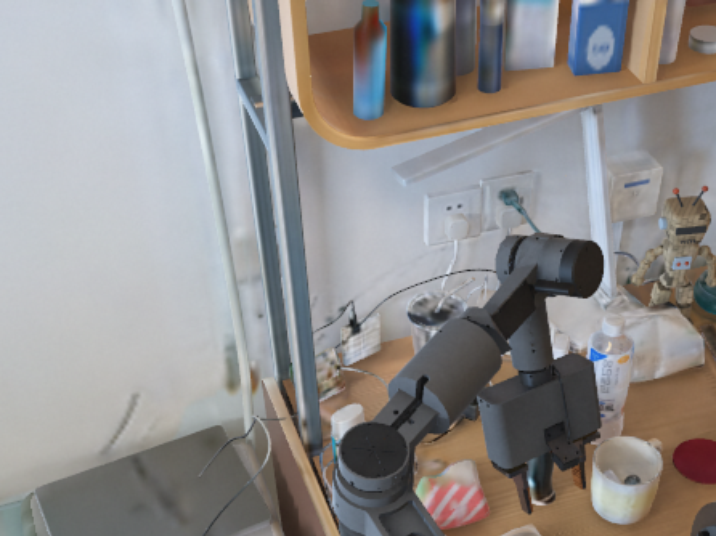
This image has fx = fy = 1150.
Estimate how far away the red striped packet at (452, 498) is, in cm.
157.9
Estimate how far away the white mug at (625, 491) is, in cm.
147.7
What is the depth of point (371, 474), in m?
1.031
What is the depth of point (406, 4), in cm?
117.9
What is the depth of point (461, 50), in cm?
129.0
